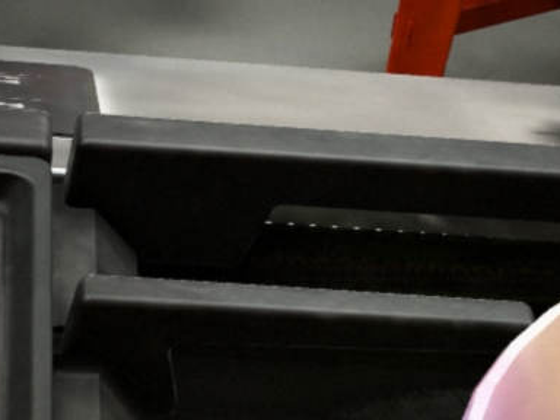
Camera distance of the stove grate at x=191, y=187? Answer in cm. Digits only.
54.9
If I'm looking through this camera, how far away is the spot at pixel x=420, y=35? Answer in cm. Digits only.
244.0
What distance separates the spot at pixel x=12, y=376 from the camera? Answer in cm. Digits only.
47.5
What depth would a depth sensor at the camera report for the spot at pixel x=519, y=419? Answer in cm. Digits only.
34.6
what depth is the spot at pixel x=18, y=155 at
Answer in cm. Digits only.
53.8
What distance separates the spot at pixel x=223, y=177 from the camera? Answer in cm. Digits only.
54.8
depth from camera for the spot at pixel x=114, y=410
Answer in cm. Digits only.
49.5
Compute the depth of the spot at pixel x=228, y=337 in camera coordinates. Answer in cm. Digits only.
49.8
